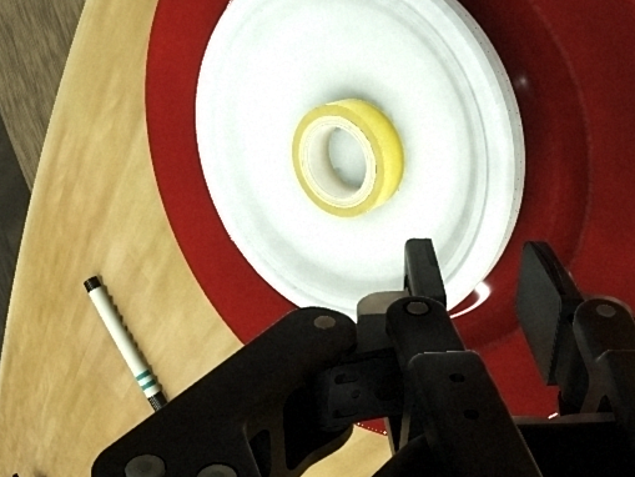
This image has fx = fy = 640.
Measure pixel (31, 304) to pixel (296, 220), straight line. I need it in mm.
~397 millimeters

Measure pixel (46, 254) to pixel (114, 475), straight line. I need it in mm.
~482 millimeters

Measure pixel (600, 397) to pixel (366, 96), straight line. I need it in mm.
~170 millimeters

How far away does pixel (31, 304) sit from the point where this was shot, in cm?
~57.5 centimeters

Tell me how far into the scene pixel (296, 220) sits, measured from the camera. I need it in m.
~0.289 meters

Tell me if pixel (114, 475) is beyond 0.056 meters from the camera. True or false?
true

